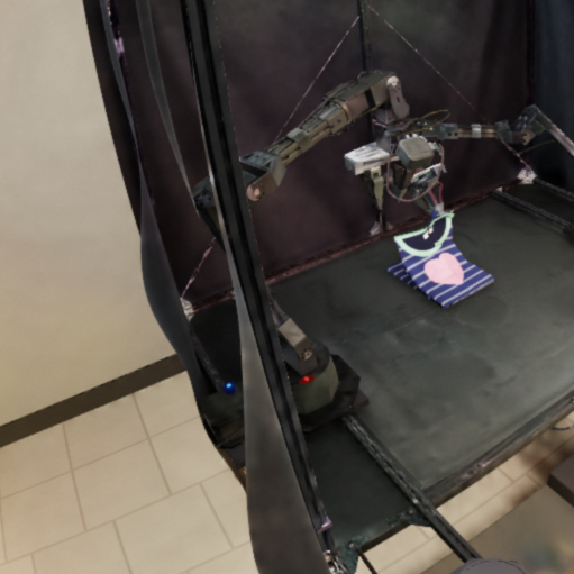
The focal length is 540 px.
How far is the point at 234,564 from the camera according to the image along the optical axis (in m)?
1.526

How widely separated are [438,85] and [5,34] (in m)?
1.376

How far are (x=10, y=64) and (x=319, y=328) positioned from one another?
131.8 cm

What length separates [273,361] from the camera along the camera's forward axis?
0.510 metres

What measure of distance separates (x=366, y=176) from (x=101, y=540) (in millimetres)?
1523

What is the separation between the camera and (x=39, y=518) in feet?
5.779

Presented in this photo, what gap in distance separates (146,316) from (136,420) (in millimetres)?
430

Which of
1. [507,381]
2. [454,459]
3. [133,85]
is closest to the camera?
[454,459]

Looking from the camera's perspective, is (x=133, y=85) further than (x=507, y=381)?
Yes

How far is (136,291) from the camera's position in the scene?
209.0 centimetres

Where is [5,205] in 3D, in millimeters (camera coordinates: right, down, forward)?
(-1003, -268, 1717)

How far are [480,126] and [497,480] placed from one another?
44.16 inches

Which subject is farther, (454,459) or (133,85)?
(133,85)

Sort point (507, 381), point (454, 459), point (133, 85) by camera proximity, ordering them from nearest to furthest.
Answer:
1. point (454, 459)
2. point (507, 381)
3. point (133, 85)

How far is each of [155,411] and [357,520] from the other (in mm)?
1531

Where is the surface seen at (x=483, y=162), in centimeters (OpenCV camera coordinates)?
(60.2, -38.7, 155.3)

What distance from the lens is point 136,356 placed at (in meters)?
2.218

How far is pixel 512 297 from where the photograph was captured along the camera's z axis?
3.818ft

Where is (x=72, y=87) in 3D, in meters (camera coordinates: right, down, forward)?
(-0.745, -0.650, 1.643)

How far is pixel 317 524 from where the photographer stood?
65.7cm

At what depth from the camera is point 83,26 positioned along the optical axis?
1.562m

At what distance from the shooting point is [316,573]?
568 millimetres
